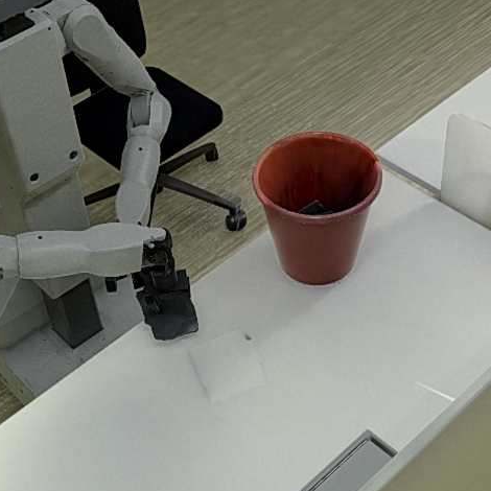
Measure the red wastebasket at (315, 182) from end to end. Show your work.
Physical size ≈ 36.4 cm
Endpoints: (285, 272), (332, 132)
Apparent size = √((332 - 285)² + (272 - 132)²) = 148 px
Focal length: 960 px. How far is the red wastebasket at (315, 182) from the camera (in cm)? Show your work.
Depth = focal length · physical size / apparent size = 960 · 36.4 / 148 = 236.1 cm
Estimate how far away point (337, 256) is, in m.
2.324
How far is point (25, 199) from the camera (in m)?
2.490
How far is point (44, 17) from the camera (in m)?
2.216
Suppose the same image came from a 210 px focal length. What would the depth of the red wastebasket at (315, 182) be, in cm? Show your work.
Depth = focal length · physical size / apparent size = 210 · 36.4 / 148 = 51.6 cm
